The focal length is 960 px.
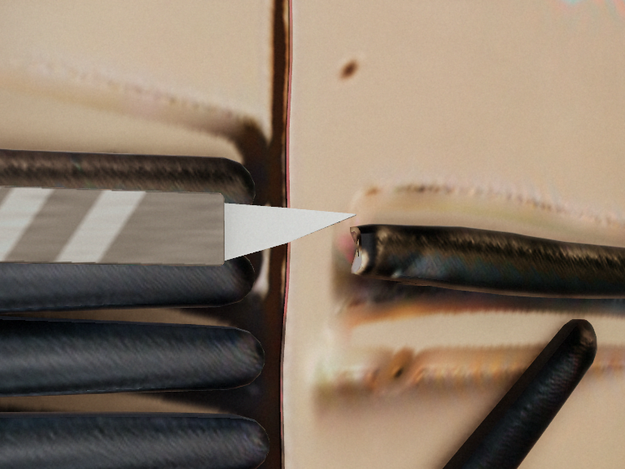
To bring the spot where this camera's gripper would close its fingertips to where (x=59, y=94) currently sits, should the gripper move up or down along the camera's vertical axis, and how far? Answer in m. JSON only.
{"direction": "up", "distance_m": 0.044}

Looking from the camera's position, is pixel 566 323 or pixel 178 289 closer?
pixel 178 289

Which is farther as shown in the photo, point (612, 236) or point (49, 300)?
point (612, 236)

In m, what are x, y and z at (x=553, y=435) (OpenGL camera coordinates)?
(0.108, -0.090, -0.434)

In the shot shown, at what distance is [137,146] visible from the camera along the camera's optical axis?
33.1 centimetres

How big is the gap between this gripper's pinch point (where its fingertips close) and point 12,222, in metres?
0.018

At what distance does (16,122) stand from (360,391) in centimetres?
16.3

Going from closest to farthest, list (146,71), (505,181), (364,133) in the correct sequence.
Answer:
(146,71) → (364,133) → (505,181)

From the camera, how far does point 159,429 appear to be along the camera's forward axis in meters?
0.311

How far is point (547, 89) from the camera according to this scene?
463 millimetres

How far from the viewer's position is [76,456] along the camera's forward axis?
11.44 inches

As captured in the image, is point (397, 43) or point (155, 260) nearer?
point (155, 260)

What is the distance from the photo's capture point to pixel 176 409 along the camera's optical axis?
32.7 centimetres

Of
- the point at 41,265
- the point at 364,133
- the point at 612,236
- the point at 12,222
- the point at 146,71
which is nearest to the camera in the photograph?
the point at 12,222

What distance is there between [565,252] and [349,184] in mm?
112

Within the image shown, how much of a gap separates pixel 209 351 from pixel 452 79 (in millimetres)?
175

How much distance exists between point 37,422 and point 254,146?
0.430ft

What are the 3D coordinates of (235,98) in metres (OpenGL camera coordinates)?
(-0.029, 0.050, -0.358)

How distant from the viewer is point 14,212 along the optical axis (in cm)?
19.6

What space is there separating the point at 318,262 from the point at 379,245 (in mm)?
24

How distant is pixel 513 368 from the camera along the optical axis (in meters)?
0.424

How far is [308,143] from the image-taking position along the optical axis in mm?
372

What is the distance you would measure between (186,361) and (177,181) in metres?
0.061

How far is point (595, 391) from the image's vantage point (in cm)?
45.6

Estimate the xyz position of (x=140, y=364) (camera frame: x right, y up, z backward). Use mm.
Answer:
(-55, -42, -309)

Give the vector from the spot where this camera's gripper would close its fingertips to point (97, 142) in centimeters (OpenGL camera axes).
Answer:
(0.4, 2.9, -13.5)
